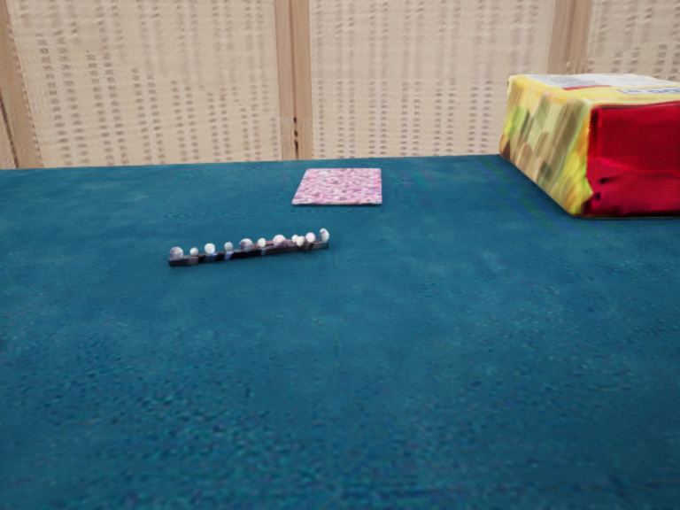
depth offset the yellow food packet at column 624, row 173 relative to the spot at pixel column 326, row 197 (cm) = -5.7
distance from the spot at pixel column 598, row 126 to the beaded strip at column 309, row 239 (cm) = 16.5
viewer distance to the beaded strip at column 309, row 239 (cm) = 26.5
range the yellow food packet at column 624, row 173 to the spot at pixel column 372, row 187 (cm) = 15.3
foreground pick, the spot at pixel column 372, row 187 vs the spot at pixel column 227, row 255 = spot at pixel column 227, row 255
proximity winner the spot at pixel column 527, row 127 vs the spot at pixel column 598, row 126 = spot at pixel column 598, row 126
